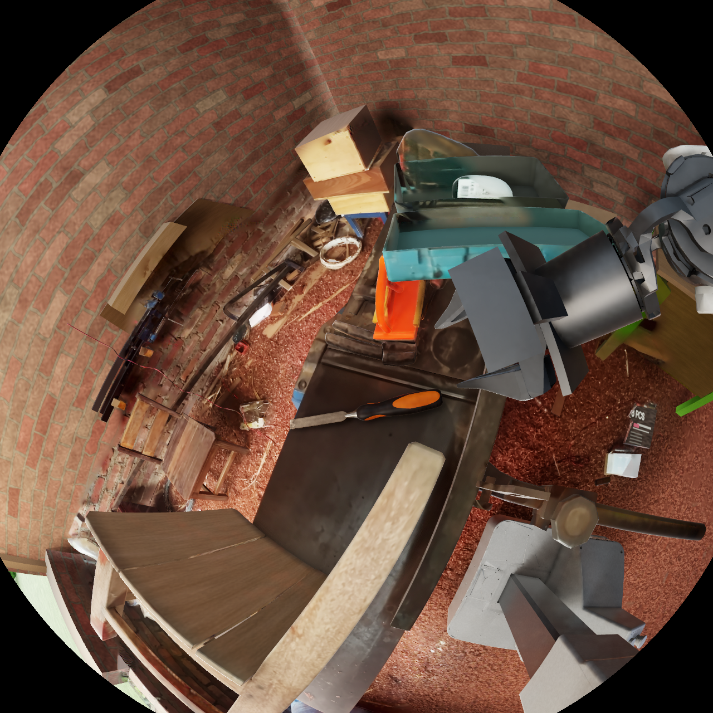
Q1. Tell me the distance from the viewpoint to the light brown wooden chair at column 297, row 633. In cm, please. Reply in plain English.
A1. About 12.8cm.

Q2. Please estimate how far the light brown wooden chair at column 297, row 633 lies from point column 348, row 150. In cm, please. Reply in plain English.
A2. Roughly 148.1cm in a straight line.

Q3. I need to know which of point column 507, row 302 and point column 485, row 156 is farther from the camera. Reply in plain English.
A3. My answer is point column 485, row 156.

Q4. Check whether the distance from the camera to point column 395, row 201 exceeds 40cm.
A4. Yep.

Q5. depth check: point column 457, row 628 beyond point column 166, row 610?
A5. Yep.

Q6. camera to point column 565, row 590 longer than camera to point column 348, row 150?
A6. Nope.

